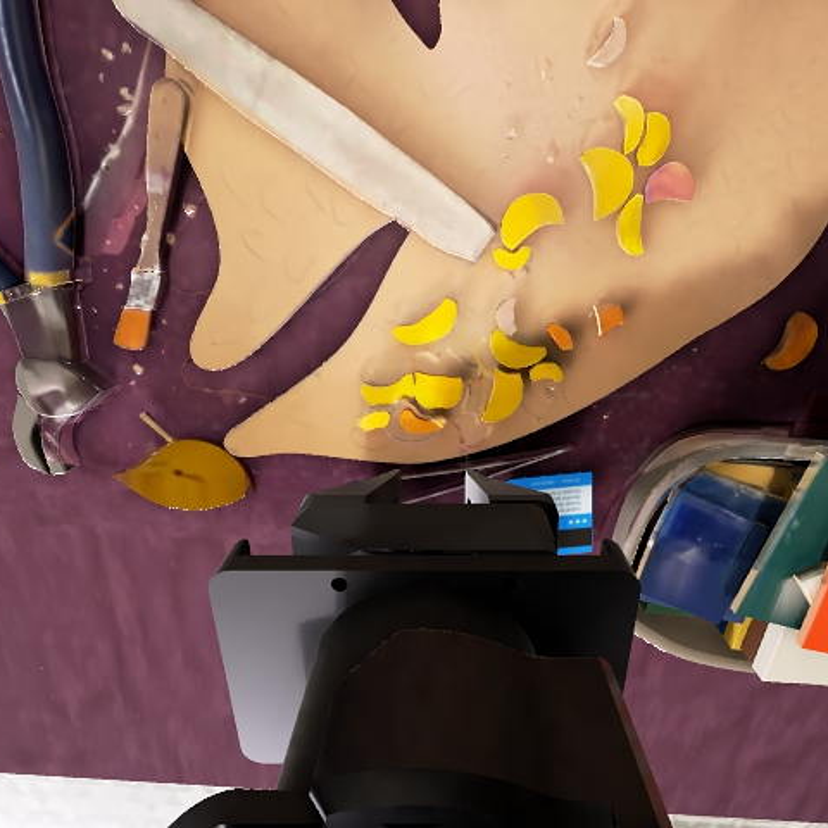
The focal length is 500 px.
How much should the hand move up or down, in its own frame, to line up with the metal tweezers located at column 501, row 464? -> Down by 1.4 cm
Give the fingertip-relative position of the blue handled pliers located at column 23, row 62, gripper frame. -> Left by 16.6 cm, then up by 16.9 cm, then forward by 4.2 cm
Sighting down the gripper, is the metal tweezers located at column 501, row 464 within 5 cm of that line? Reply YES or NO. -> YES
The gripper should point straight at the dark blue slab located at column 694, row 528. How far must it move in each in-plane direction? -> Right by 13.0 cm, then down by 3.4 cm
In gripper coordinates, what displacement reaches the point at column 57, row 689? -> Left by 25.9 cm, then down by 18.9 cm, then forward by 5.5 cm
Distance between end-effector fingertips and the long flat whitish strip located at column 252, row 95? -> Approx. 18.0 cm
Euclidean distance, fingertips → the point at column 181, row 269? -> Approx. 16.1 cm
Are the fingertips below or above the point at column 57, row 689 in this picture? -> Above
